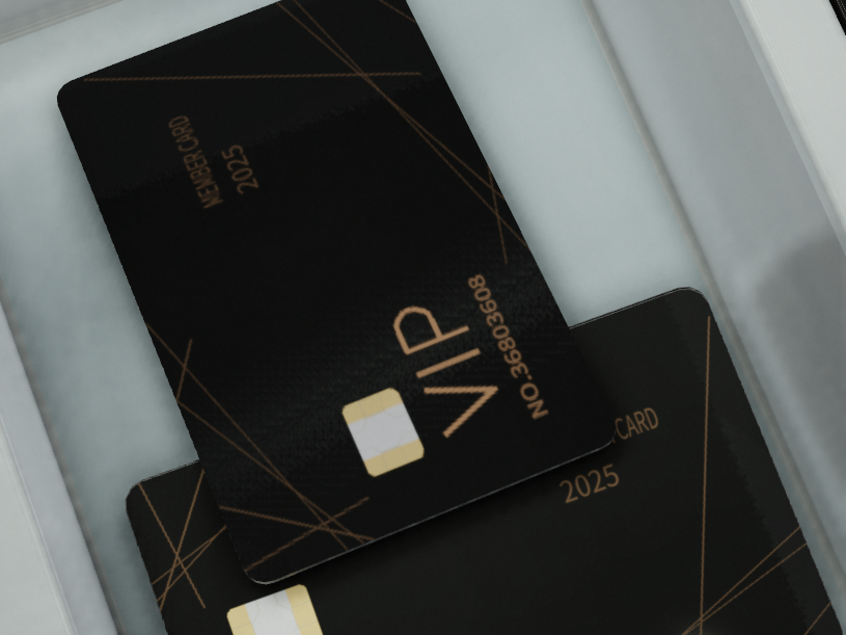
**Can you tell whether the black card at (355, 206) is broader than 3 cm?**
Yes

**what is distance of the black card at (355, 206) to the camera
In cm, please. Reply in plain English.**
It's roughly 38.6 cm from the lens.

